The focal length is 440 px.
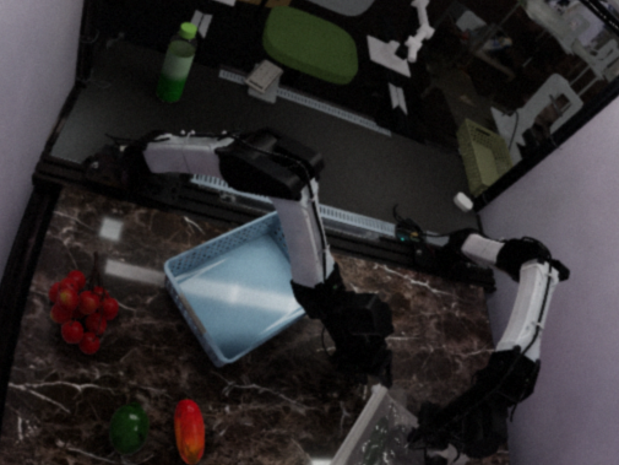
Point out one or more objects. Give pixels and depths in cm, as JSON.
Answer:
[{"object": "dark green produce", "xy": [132, 437], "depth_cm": 59.8}, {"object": "olive basket", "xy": [479, 161], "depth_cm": 152.6}, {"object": "red orange mango", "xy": [195, 442], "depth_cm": 65.0}, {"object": "blue plastic basket", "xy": [228, 301], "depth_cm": 85.1}, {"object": "green bottle", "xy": [170, 74], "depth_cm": 94.9}]

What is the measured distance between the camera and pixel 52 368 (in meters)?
0.642

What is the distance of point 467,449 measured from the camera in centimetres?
59.6

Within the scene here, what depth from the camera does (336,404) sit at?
0.839 meters

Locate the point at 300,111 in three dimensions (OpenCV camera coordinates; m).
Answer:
(-0.026, -0.344, 1.227)

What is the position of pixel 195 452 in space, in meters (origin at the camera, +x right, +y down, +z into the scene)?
(-0.187, 0.355, 0.644)

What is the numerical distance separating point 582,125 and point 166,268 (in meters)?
1.086

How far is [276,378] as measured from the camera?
0.816 meters

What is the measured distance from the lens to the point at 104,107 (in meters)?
0.941

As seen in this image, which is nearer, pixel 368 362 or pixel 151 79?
pixel 368 362

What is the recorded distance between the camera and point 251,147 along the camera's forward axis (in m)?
0.604

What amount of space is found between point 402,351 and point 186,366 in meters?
0.485

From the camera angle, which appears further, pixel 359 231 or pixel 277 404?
pixel 359 231

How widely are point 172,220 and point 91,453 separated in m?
0.483

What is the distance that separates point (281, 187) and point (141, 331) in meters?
0.391

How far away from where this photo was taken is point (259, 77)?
3.916ft

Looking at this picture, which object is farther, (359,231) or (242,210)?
(359,231)

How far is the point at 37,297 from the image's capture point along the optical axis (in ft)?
2.251
